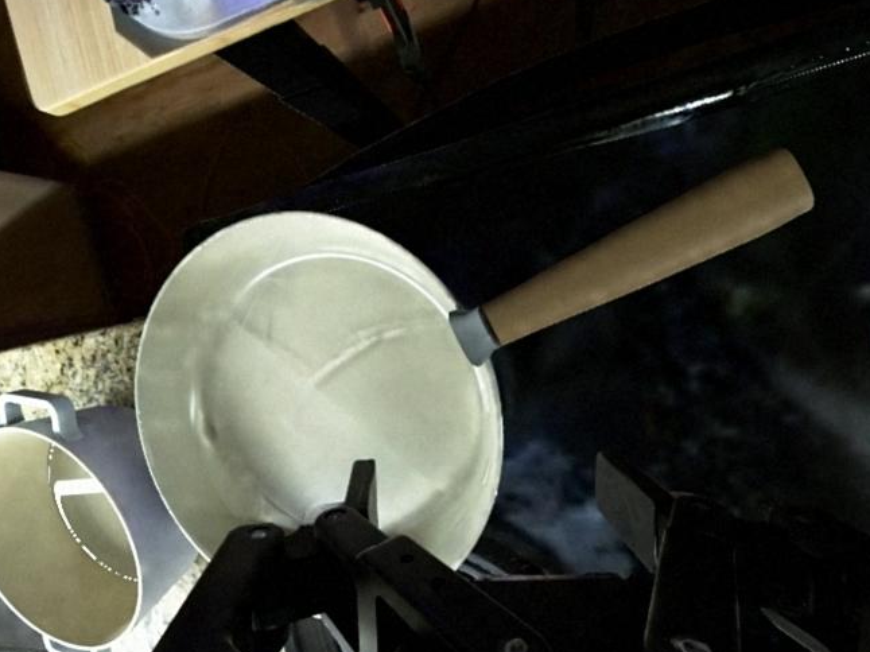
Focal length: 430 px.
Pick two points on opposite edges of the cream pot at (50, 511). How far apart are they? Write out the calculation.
Actual size ≈ 27.3 cm
Edges: (14, 390), (124, 638)
Size in the image = √((124 - 14)² + (638 - 390)²) = 271 px
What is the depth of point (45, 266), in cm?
133.4
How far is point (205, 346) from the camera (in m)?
0.37
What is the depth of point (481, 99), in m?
0.35
